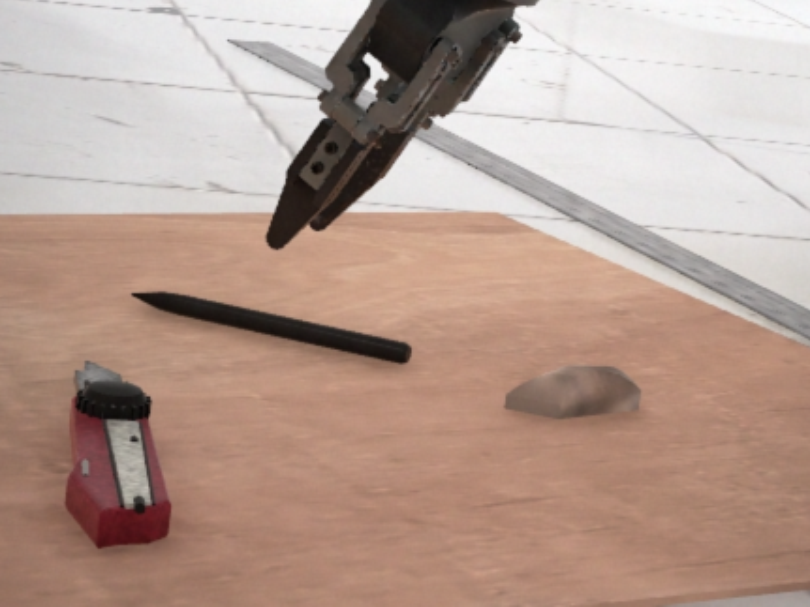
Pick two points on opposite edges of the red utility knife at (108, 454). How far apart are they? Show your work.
Actual size ≈ 2.9 cm
Endpoints: (71, 454), (157, 454)
Apparent size = 157 - 71 = 86 px
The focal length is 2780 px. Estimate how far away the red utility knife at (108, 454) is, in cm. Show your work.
Depth = focal length * actual size / apparent size = 2780 * 2.9 / 86 = 93.7 cm
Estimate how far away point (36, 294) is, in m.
1.163
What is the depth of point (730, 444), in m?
1.082
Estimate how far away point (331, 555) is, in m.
0.893
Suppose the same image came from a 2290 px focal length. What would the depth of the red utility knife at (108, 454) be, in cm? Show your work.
Depth = focal length * actual size / apparent size = 2290 * 2.9 / 86 = 77.2 cm
